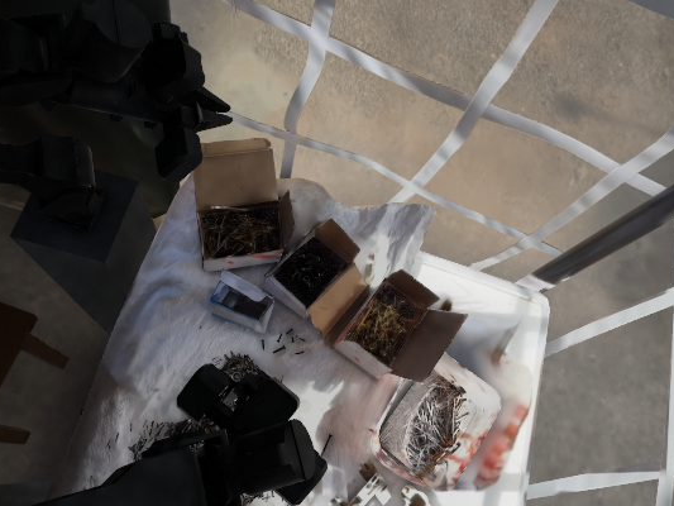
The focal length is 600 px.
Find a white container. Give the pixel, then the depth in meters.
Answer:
(477,423), 0.891 meters

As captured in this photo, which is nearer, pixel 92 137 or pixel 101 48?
pixel 101 48

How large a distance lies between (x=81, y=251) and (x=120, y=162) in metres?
0.546

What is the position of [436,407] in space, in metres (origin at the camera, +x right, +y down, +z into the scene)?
(0.148, 0.229, 0.882)

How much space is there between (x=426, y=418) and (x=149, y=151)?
0.802 metres

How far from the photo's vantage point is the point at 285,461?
1.763 ft

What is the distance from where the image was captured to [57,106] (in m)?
1.246

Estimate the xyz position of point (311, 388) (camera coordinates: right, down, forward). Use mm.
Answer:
(-37, 200, 881)

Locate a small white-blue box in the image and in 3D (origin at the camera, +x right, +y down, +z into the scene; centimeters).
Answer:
[242, 308], at (-14.1, 8.2, 89.7)

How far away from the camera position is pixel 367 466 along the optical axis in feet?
2.807

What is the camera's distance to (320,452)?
0.854m

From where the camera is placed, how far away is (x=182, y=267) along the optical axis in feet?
2.991

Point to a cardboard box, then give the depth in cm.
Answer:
[223, 167], 87.9 cm

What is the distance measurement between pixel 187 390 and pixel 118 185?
400mm

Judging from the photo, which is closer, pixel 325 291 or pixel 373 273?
pixel 325 291

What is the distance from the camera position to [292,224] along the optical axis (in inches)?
33.60

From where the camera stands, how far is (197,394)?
687 millimetres

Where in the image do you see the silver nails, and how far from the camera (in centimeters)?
[434, 404], 88.6 centimeters

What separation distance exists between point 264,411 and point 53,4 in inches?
29.69

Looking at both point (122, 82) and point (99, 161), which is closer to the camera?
point (122, 82)

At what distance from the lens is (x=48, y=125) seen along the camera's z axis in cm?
134.8
